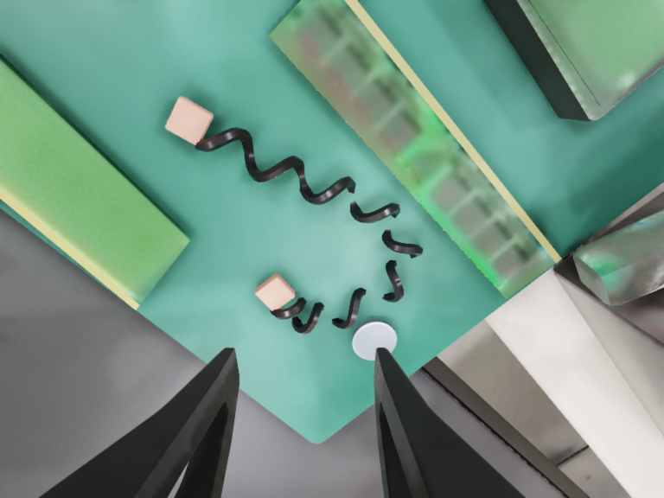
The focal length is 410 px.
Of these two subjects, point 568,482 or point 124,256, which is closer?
point 124,256

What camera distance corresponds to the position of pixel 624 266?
0.441 feet

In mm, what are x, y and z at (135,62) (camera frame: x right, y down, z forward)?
(-65, -61, 136)

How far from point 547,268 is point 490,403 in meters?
1.173

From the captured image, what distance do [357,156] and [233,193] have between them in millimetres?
48

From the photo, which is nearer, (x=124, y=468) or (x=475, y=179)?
(x=124, y=468)

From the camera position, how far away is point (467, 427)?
223mm

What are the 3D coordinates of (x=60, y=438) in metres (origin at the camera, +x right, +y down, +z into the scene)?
(-0.131, 0.091, 0.199)

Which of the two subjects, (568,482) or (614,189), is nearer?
(614,189)

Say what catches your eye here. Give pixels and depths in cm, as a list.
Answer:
- green ram stick (463, 189): 15.9 cm
- black coiled cable (193, 124): 13.8 cm
- coin battery (375, 334): 17.9 cm

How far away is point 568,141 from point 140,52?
15.8 centimetres

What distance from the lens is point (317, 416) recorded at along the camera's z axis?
19.7 centimetres

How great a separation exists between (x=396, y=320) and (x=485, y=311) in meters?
0.041

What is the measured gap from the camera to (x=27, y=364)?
18.3 cm

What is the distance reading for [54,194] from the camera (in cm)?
14.5

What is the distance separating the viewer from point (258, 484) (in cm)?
22.3

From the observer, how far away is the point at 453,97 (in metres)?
0.150

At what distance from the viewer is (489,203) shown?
16.2 cm
